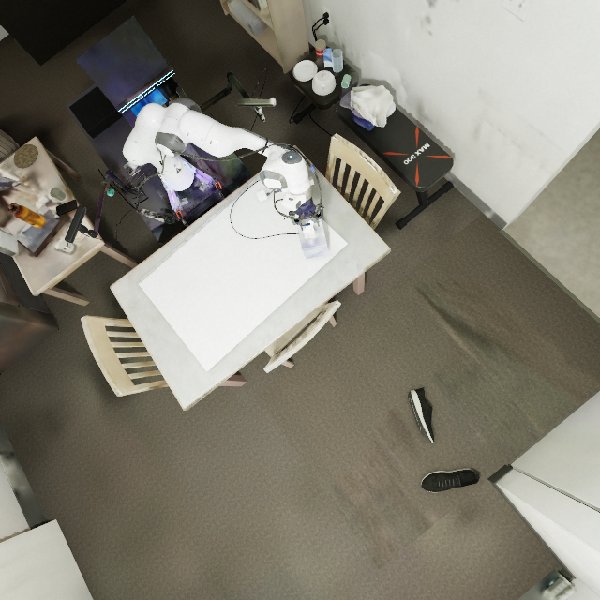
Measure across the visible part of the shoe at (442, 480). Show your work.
True size ≈ 31.1 cm
Edge pixels: (421, 483), (478, 476)
Size in the image = sqrt((478 - 421)^2 + (483 - 476)^2) = 57 px
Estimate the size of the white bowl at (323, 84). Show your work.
True size ≈ 14.5 cm
Edge pixels: (312, 82), (335, 82)
Size in the image = 335 - 312 = 23 px
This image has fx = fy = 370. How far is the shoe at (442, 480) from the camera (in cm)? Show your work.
Depth = focal length * true size / size in the image = 370 * 31.1 / 57 = 201.9 cm
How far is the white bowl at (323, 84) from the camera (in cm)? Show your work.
Depth = focal length * true size / size in the image = 370 * 14.5 / 23 = 233.3 cm
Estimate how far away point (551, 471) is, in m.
1.735
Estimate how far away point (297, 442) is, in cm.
230.8
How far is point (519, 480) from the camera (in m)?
1.850
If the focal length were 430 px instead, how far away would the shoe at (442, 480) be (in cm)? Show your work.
Depth = focal length * true size / size in the image = 430 * 31.1 / 57 = 234.6 cm
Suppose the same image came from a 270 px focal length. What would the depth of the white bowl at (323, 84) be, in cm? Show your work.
Depth = focal length * true size / size in the image = 270 * 14.5 / 23 = 170.2 cm
